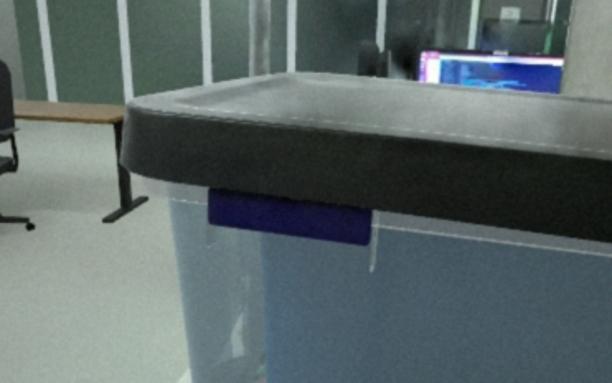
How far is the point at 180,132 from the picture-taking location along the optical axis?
13.03 inches

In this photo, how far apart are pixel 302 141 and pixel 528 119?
0.696 ft

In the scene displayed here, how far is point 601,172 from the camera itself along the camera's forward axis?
0.893 feet

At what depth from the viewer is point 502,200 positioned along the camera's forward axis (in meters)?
0.287

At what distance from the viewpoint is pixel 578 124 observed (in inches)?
16.63

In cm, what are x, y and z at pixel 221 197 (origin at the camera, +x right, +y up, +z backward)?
(-4.9, -0.4, -33.2)

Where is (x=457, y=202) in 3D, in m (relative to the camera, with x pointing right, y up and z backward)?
(0.080, -0.006, -0.293)

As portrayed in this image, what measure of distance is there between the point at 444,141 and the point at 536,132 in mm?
107

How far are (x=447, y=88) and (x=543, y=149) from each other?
1.239 feet

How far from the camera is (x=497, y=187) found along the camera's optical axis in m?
0.287

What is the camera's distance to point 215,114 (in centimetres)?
33.5

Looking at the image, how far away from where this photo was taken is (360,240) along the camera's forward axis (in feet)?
1.034

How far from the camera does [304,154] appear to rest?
1.024 ft

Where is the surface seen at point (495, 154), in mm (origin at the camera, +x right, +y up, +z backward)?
(97, 19, -285)

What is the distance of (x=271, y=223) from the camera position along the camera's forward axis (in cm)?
32.8

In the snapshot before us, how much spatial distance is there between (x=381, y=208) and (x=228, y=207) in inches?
3.58

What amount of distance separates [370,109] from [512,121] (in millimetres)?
105

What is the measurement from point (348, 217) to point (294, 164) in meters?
0.042
